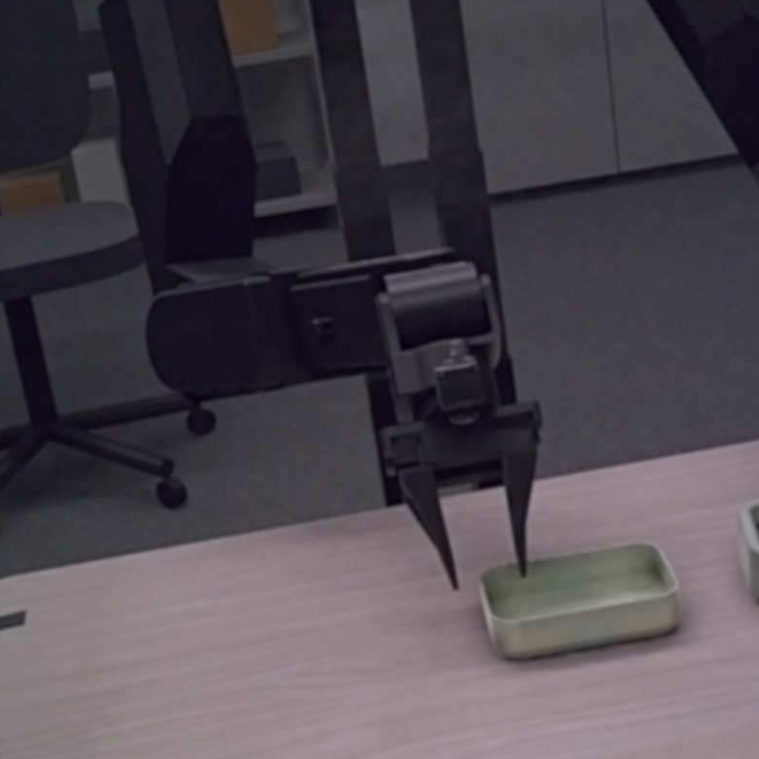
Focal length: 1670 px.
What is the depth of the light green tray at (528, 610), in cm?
106.2
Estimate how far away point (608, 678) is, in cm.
98.4
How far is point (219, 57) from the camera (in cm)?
133.6
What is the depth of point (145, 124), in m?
1.325
